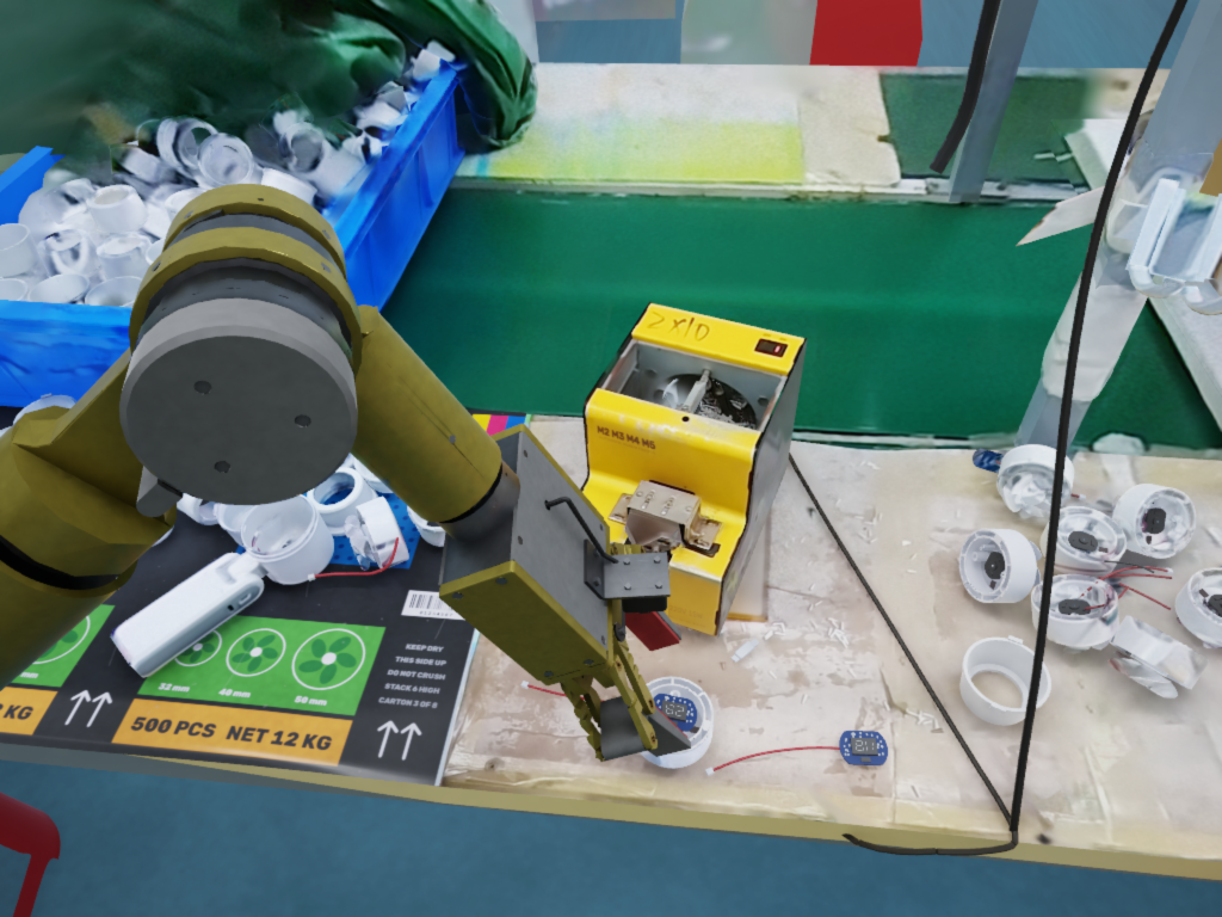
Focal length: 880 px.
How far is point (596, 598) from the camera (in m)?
0.445
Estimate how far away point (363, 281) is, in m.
0.878
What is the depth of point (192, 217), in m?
0.291
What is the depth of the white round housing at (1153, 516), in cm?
66.3
